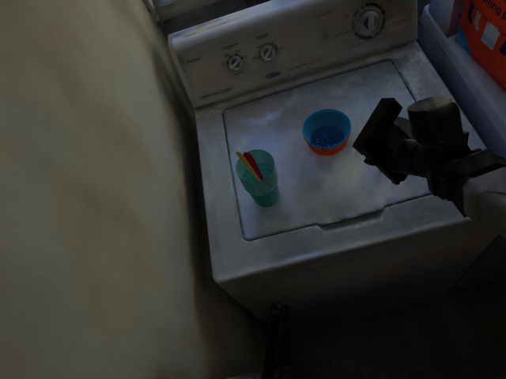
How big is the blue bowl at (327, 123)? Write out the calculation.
Actual size: about 12.1 cm
Edge pixels: (302, 129), (350, 129)
Size in pixels = 350 - 302 = 48 px
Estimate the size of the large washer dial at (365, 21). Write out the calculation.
Actual size: about 6.5 cm
Edge pixels: (356, 21), (380, 21)
Size in pixels = 380 - 356 = 24 px
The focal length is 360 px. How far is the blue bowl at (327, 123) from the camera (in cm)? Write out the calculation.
Depth = focal length * actual size / size in pixels = 360 * 12.1 / 48 = 90.8 cm
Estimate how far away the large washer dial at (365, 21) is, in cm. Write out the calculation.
Depth = focal length * actual size / size in pixels = 360 * 6.5 / 24 = 97.5 cm
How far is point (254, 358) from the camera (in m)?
1.259
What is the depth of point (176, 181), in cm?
94.3
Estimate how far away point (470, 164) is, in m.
0.455
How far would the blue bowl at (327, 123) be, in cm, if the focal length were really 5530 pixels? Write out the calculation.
Depth = focal length * actual size / size in pixels = 5530 * 12.1 / 48 = 1394.0 cm
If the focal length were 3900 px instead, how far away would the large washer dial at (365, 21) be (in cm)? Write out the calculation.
Depth = focal length * actual size / size in pixels = 3900 * 6.5 / 24 = 1056.2 cm
